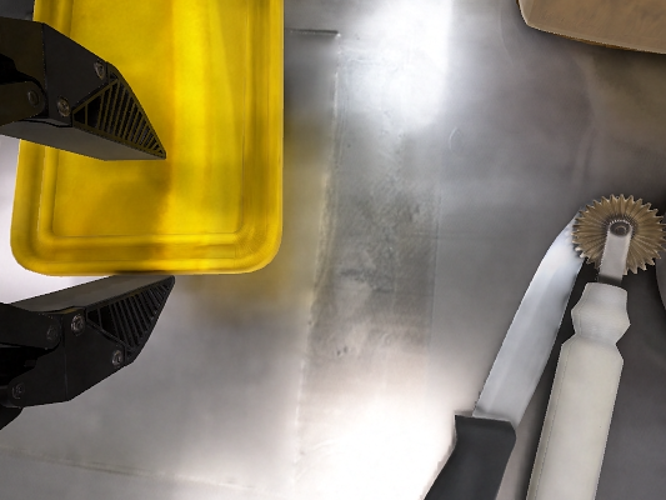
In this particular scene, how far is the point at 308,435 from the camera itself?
24.1cm

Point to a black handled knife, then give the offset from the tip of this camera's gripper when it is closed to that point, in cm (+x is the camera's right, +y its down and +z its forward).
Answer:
[500, 399], offset (16.9, 9.2, 4.3)

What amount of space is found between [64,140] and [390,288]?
0.17m

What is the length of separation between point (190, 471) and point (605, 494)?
0.709ft

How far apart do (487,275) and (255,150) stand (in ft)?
0.47

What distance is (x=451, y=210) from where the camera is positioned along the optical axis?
25.8cm

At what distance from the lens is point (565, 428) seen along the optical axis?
0.21m

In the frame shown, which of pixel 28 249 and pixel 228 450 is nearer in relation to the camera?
pixel 28 249

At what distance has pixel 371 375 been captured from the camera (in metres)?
0.24

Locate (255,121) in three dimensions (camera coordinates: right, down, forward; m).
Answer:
(-0.034, -0.056, 0.197)

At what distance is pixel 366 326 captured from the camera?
249 millimetres

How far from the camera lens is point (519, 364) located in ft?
0.78

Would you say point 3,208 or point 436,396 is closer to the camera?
point 436,396

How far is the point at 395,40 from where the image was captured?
0.912 ft

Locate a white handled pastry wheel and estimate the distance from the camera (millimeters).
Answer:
[605,236], 235 millimeters

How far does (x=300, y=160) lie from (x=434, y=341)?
0.426ft

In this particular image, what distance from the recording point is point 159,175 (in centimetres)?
19.6

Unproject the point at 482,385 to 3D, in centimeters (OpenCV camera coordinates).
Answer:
(8.1, 7.3, 24.0)
